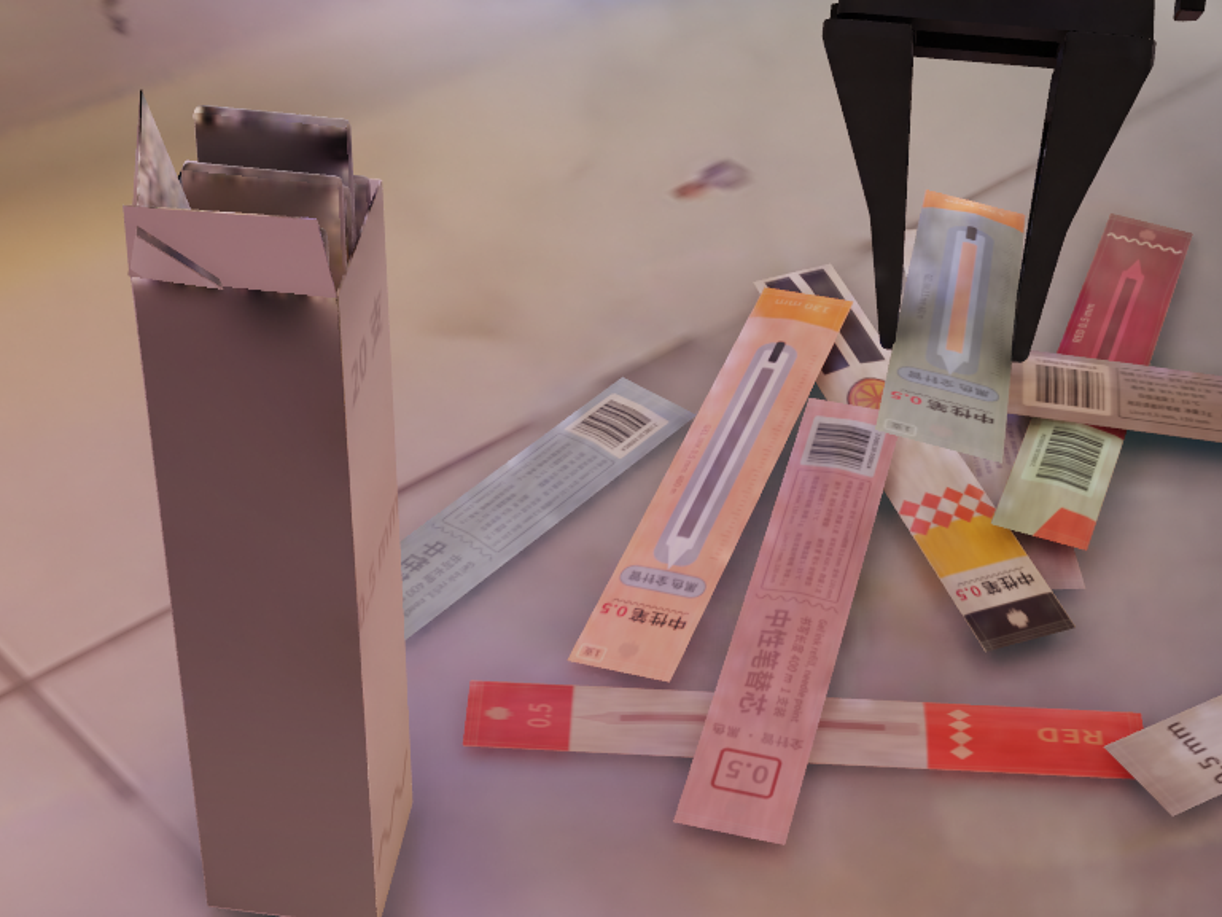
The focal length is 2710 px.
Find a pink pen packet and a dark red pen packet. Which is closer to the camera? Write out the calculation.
Pink pen packet: at (774, 717), depth ≈ 69.2 cm
Dark red pen packet: at (1128, 312), depth ≈ 82.9 cm
Comparison: 69.2 < 82.9
Answer: pink pen packet
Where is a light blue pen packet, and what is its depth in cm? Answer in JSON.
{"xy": [494, 529], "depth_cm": 75.2}
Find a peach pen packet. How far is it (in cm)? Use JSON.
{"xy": [750, 437], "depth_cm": 77.9}
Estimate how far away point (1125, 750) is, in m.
0.686
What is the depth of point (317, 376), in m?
0.541
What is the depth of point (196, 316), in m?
0.536
